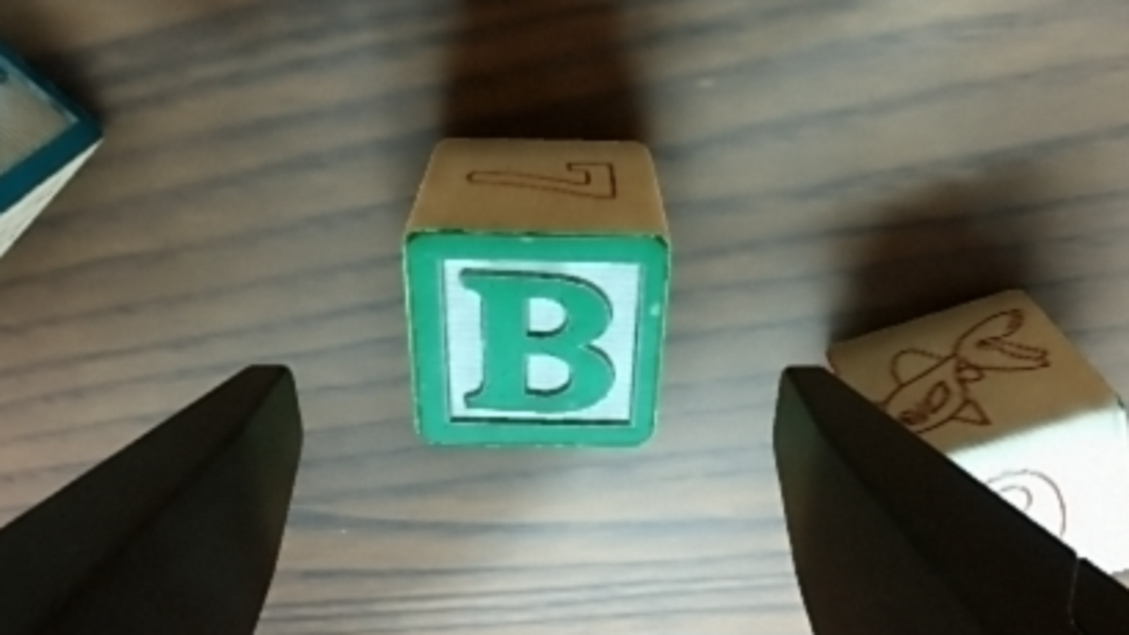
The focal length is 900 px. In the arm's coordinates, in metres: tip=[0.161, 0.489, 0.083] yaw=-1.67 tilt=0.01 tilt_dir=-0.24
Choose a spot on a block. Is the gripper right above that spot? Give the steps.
Block: pixel (514, 316)
Spot straight below the gripper: (539, 353)
Gap right in the picture ≈ -0.002 m
Gap up in the picture ≈ 0.005 m
Picture right, in the arm's axes = (cos(yaw), sin(yaw)) = (cos(-1.67), sin(-1.67)) = (-0.099, -0.995)
Picture up, in the arm's axes = (-sin(yaw), cos(yaw)) = (0.995, -0.099)
Move = gap right × picture right + gap up × picture up = -0.002 × (-0.099, -0.995) + 0.005 × (0.995, -0.099) = (0.005, 0.001) m
Target = tip + move = (0.161, 0.489) + (0.005, 0.001) = (0.166, 0.490) m
Length of the move = √(0.005² + 0.001²) = 0.005 m
Lined up (within 0.02 m)? 0.005 < 0.02, so yes
